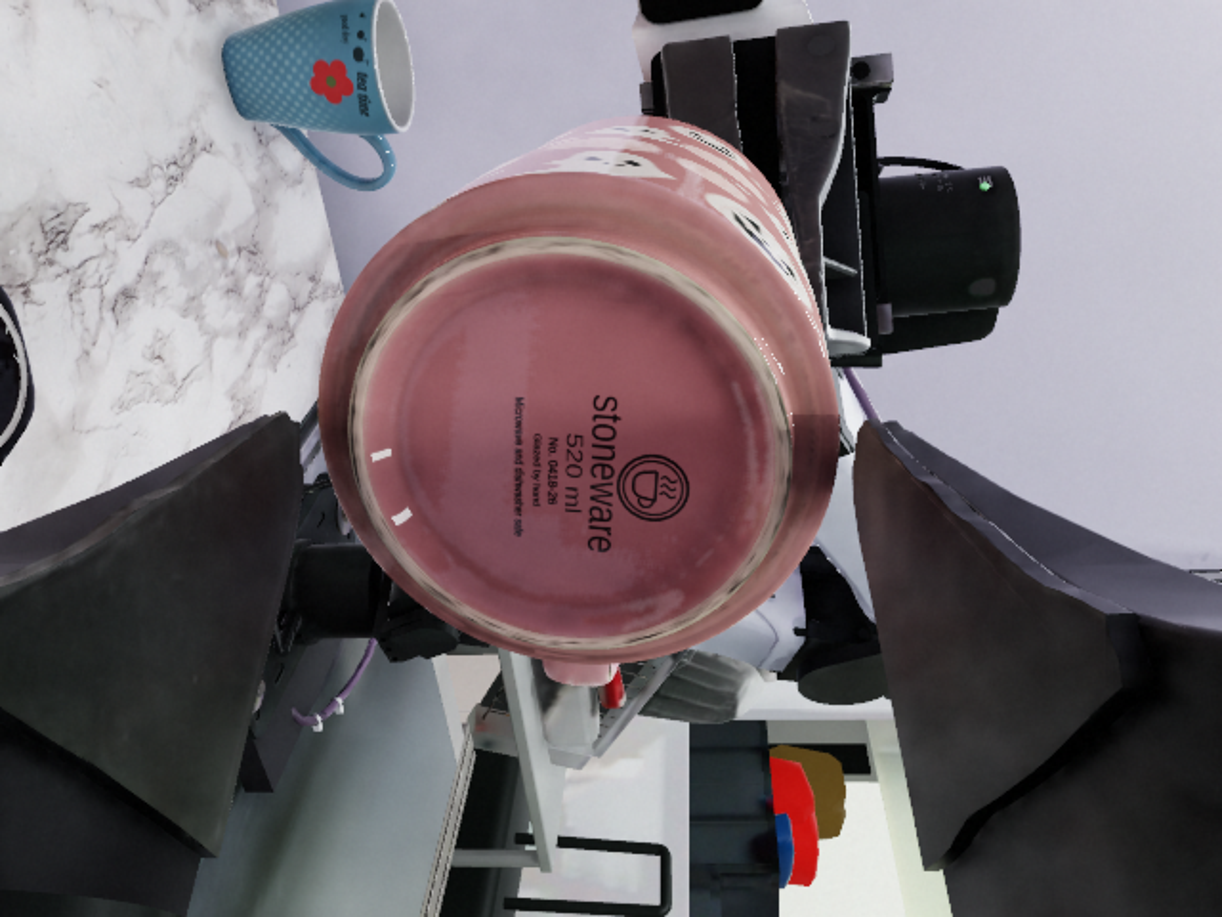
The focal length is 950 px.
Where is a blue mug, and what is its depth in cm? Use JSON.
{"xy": [329, 42], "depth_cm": 58.3}
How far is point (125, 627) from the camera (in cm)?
10.1
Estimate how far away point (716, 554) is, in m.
0.158
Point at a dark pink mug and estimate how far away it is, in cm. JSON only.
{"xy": [560, 407], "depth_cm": 15.2}
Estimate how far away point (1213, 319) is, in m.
0.816
